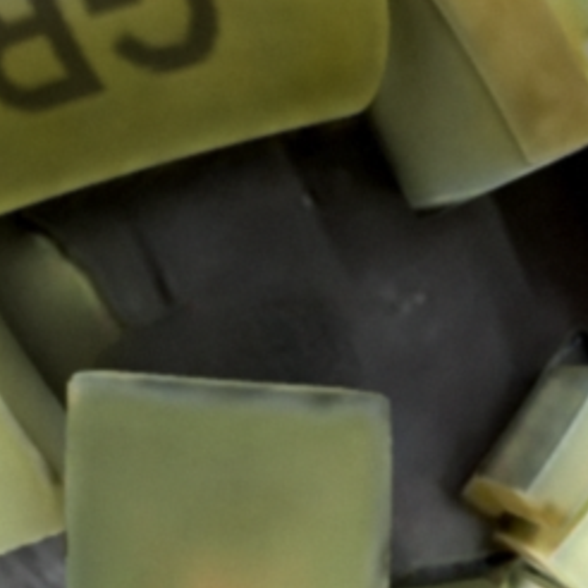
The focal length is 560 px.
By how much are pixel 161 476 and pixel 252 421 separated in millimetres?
10

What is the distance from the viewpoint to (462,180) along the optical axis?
0.11 m

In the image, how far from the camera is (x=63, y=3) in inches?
2.55

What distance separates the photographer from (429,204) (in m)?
0.13

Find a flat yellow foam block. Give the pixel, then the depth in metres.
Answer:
(194, 555), 0.050 metres

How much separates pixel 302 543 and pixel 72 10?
0.07m

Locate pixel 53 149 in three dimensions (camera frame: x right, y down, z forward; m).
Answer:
(-0.036, -0.023, 0.078)

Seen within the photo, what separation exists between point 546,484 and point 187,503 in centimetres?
9.2

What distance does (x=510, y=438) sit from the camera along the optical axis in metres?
0.13

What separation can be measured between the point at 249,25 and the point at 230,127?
0.02 meters

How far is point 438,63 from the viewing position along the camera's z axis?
99mm

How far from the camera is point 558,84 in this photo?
9.4 cm

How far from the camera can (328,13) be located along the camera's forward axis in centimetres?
8.0

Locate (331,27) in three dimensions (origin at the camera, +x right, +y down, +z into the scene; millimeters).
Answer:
(7, -41, 81)

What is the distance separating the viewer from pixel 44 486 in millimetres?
77
